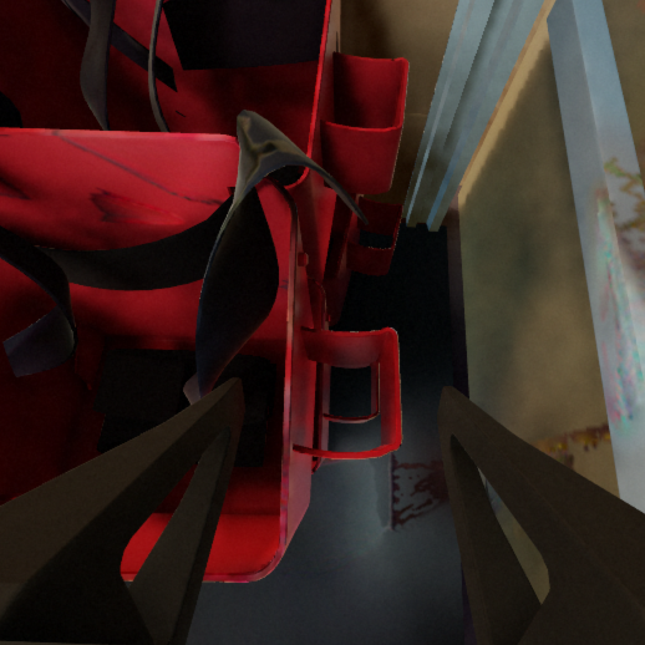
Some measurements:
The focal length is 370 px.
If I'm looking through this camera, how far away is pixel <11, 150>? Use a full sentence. Seen from the camera, pixel <11, 150> lies at a depth of 0.108 meters.
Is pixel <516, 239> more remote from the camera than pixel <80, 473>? Yep.
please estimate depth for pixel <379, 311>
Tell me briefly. Along the camera's viewing axis, pixel <379, 311> is 0.373 meters out.
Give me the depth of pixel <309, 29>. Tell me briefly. The camera depth at pixel <309, 29> is 0.166 meters.
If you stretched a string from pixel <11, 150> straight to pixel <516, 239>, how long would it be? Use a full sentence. The actual distance between pixel <11, 150> and pixel <516, 239> is close to 0.275 meters.
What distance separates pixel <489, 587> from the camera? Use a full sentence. From where the picture was taken, pixel <489, 587> is about 0.086 meters away.
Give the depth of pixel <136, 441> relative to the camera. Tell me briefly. The camera sees pixel <136, 441> at a depth of 0.078 meters.
